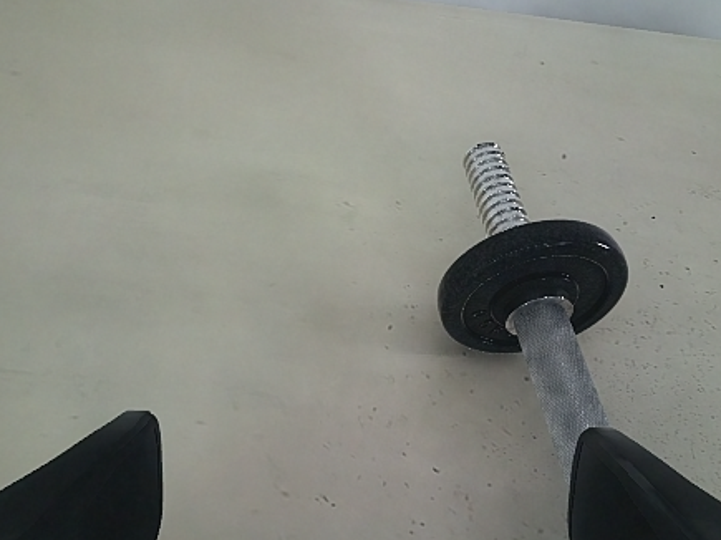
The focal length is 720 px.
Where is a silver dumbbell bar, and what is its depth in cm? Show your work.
Location: (549, 345)
Edge pixels: (537, 395), (591, 374)
Size in pixels = √((591 - 537)² + (395 - 374)²) = 58 px
Real size ≈ 2.6 cm
Depth = focal length × real size / size in pixels = 720 × 2.6 / 58 = 32.3 cm
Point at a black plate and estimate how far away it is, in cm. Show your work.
Location: (595, 269)
Edge pixels: (437, 313), (624, 256)
Size in pixels = √((624 - 437)² + (313 - 256)²) = 195 px
Real size ≈ 9.1 cm
Depth = focal length × real size / size in pixels = 720 × 9.1 / 195 = 33.6 cm
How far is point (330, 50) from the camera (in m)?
0.556
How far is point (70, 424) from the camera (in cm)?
34.1
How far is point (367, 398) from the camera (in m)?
0.368
